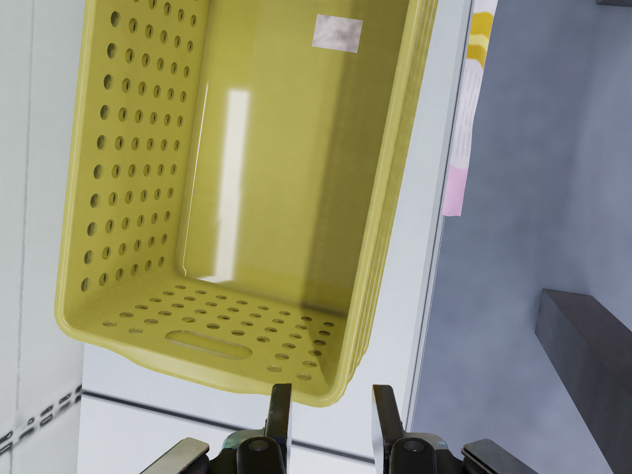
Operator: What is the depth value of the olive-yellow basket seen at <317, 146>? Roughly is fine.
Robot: 40cm
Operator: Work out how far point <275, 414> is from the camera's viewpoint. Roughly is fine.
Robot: 19cm
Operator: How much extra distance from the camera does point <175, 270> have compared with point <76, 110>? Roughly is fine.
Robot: 12cm
